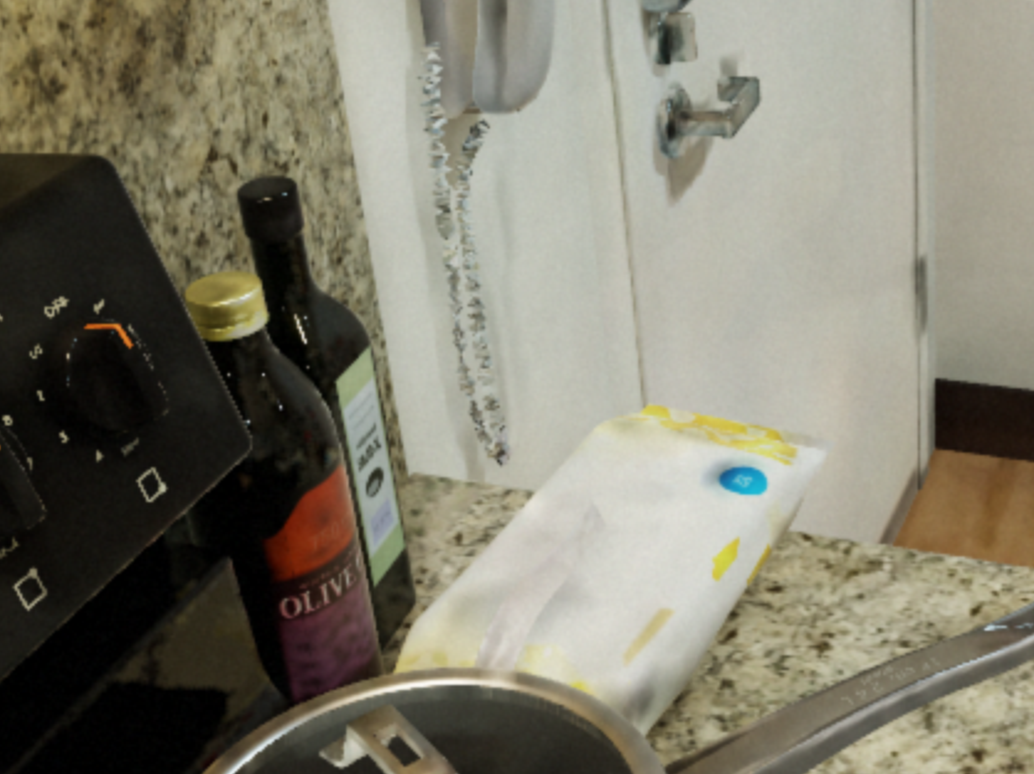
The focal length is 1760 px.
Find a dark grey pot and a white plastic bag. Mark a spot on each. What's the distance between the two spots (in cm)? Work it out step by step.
Dark grey pot: at (758, 772), depth ≈ 64.3 cm
White plastic bag: at (592, 574), depth ≈ 93.2 cm
Gap across the image ≈ 9.0 cm
Depth gap = 93.2 − 64.3 = 28.9 cm
Straight-line distance = √(gap across the image² + depth gap²) = √(9.0² + 28.9²) = 30.3 cm
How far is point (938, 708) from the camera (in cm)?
91.1
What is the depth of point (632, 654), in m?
0.879
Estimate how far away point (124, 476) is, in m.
0.704
